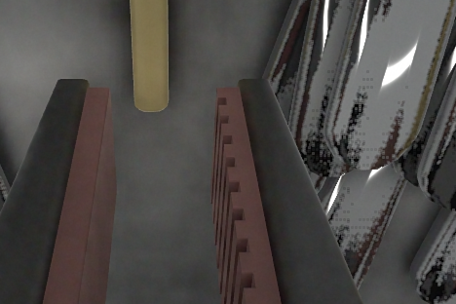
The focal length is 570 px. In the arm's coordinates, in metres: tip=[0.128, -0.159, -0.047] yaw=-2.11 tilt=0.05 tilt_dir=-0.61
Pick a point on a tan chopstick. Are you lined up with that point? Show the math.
Tan chopstick: pixel (146, 77)
Spot straight below the gripper: (163, 81)
Error right in the image ≈ -0.003 m
Error up in the image ≈ 0.002 m
Image right, in the arm's axes = (cos(yaw), sin(yaw)) = (cos(-2.11), sin(-2.11)) = (-0.513, -0.858)
Image up, in the arm's axes = (-sin(yaw), cos(yaw)) = (0.858, -0.513)
Move = error right * image right + error up * image up = -0.003 * (-0.513, -0.858) + 0.002 * (0.858, -0.513) = (0.003, 0.002) m
Goal = tip + move = (0.128, -0.159) + (0.003, 0.002) = (0.131, -0.157) m
Distance to move = sqrt(0.003^2 + 0.002^2) = 0.004 m
Lined up (within 0.02 m)? 0.004 < 0.02, so yes
